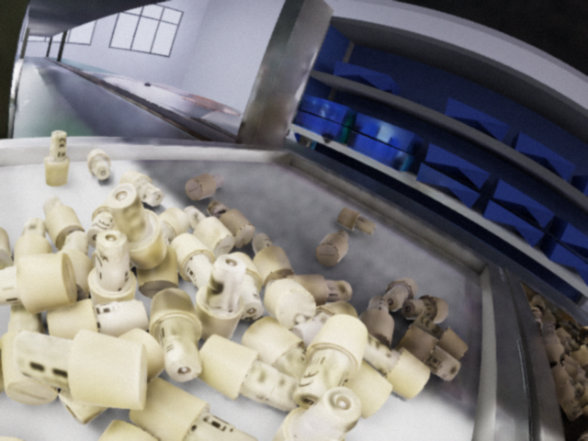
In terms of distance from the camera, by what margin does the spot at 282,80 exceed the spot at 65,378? 0.420 metres
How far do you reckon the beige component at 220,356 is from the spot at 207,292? 0.028 metres
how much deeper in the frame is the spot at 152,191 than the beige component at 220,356 0.093 metres
